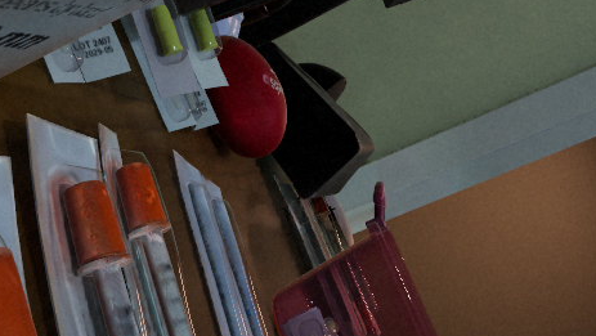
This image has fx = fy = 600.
The picture puts the pink container at pixel <363, 321> at a depth of 29 centimetres.
The camera sees the spot at <259, 134> at a depth of 33 centimetres.
The spot at <346, 93> appears at a camera distance of 108 centimetres.
Straight-line distance, the pink container at pixel <363, 321> to the spot at <587, 27>: 92 centimetres.
In camera coordinates, the spot at <473, 103> has a depth of 106 centimetres.
Ranking the spot at <37, 258> and the spot at <523, 80> by depth, the farther comes out as the spot at <523, 80>.
Relative to the camera, the spot at <438, 43> sits at a depth of 106 centimetres.
The spot at <587, 27> is at a depth of 104 centimetres.
